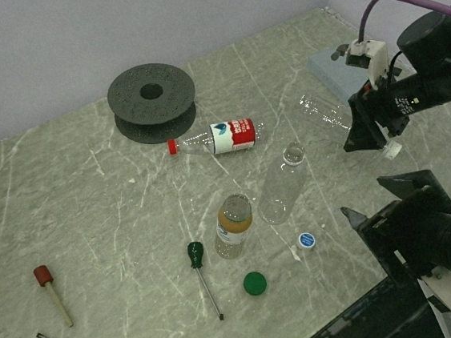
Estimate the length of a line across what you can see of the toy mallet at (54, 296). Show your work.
Physical span ≈ 12.0 cm
Endpoints: (38, 266), (71, 326)
Span in pixels = √((71 − 38)² + (326 − 266)²) = 68 px
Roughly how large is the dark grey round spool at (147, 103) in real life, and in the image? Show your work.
Physical span ≈ 20.8 cm
Endpoints: (108, 103), (194, 103)
Span in pixels = 194 − 108 = 86 px
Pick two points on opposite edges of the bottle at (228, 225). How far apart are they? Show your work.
Physical span ≈ 4.9 cm
Endpoints: (217, 224), (249, 228)
Span in pixels = √((249 − 217)² + (228 − 224)²) = 32 px
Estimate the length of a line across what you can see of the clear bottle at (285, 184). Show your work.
Physical span ≈ 6.3 cm
Endpoints: (265, 175), (301, 191)
Span in pixels = √((301 − 265)² + (191 − 175)²) = 39 px
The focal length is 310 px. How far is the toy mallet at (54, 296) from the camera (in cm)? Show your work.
Depth = focal length × physical span ÷ span in pixels = 310 × 12.0 ÷ 68 = 54.7 cm
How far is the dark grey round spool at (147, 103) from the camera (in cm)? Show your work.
Depth = focal length × physical span ÷ span in pixels = 310 × 20.8 ÷ 86 = 75.0 cm
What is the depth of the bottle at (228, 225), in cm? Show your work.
Depth = focal length × physical span ÷ span in pixels = 310 × 4.9 ÷ 32 = 47.5 cm
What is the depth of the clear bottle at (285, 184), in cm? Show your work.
Depth = focal length × physical span ÷ span in pixels = 310 × 6.3 ÷ 39 = 50.1 cm
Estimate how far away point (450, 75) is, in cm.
41.3
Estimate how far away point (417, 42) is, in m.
0.391
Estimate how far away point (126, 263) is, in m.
0.575
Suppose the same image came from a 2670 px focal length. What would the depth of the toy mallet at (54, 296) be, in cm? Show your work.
Depth = focal length × physical span ÷ span in pixels = 2670 × 12.0 ÷ 68 = 471.2 cm
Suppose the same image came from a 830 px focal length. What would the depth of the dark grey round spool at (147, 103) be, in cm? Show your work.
Depth = focal length × physical span ÷ span in pixels = 830 × 20.8 ÷ 86 = 200.7 cm
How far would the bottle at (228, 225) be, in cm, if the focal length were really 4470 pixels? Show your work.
Depth = focal length × physical span ÷ span in pixels = 4470 × 4.9 ÷ 32 = 684.5 cm
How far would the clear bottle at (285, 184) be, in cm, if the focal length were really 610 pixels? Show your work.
Depth = focal length × physical span ÷ span in pixels = 610 × 6.3 ÷ 39 = 98.5 cm
